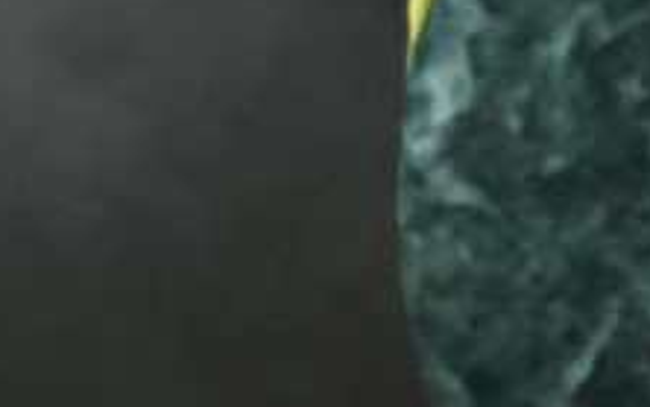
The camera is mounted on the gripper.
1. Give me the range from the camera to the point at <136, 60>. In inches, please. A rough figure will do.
~9 inches
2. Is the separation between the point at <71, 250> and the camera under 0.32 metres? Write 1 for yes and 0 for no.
1
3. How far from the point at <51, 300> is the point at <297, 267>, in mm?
~37 millimetres
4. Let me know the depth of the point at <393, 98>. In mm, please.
~219 millimetres
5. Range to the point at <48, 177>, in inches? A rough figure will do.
~9 inches
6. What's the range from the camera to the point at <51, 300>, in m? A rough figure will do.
~0.24 metres
